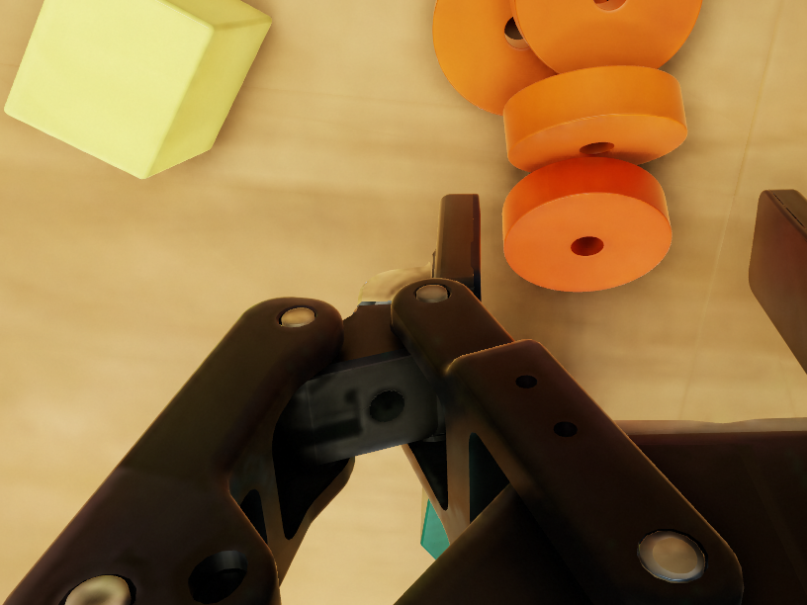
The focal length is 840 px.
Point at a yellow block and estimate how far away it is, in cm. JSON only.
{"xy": [108, 78], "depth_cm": 15.3}
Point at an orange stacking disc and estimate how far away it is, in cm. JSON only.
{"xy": [548, 215], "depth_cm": 17.3}
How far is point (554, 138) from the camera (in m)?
0.162
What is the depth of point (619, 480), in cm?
7.8
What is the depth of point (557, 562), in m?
0.078
